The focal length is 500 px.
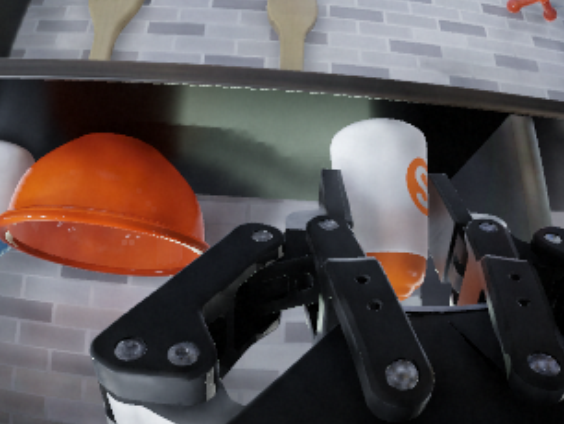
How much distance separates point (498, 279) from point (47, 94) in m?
0.185

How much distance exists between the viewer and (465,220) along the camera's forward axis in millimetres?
135

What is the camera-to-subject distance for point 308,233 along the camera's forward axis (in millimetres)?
123

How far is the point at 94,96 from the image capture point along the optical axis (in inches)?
7.64

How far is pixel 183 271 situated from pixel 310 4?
0.296 m

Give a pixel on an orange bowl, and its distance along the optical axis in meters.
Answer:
(135, 212), 0.192 meters

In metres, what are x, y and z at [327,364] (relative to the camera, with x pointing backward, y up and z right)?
(-0.085, -0.027, 0.008)

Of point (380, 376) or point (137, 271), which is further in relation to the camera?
point (137, 271)

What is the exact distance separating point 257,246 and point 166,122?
0.390 feet

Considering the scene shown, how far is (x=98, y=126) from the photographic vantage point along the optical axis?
0.718ft

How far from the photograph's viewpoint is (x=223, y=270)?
106mm

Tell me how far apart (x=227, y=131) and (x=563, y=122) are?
156 mm

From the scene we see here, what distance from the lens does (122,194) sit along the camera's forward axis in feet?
0.630

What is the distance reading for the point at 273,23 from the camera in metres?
0.338

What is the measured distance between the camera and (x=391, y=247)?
15.0cm

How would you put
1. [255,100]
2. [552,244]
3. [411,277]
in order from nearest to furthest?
[552,244]
[411,277]
[255,100]

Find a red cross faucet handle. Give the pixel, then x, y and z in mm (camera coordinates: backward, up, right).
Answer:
[515, 2], at (-321, 155, 176)

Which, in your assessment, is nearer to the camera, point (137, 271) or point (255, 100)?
point (255, 100)

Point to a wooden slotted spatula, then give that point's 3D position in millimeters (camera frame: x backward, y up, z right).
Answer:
(111, 15), at (-328, 141, -126)

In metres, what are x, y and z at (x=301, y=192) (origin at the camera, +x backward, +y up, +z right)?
(-0.293, 0.011, 0.011)
